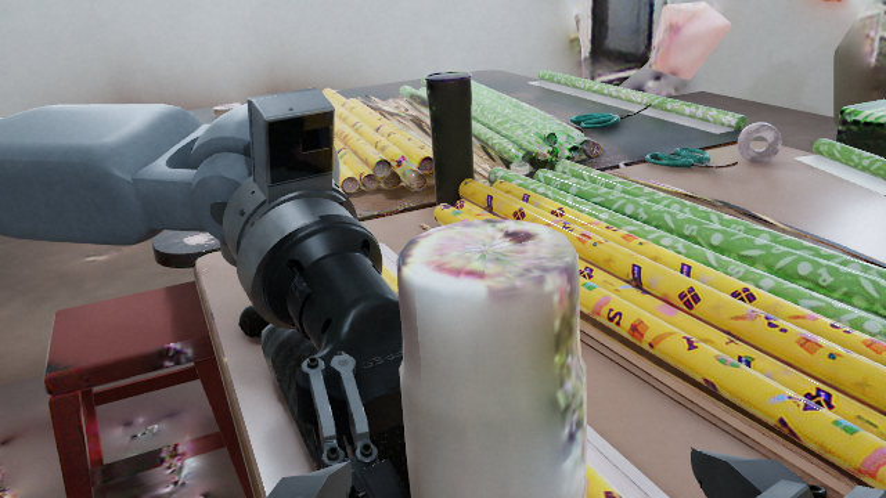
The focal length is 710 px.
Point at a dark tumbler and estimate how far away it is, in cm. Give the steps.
Location: (443, 101)
Edge pixels: (431, 140), (471, 138)
Apparent size = sqrt((471 - 431)^2 + (140 - 138)^2) = 40 px
Physical size: about 5.3 cm
Depth = focal length * physical size / apparent size = 710 * 5.3 / 40 = 94.1 cm
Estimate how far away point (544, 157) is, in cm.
112.6
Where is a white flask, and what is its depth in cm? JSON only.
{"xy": [461, 332], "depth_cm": 21.3}
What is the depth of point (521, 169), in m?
1.118
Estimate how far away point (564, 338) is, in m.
0.224
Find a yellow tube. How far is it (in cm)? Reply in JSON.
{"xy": [864, 383], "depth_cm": 48.7}
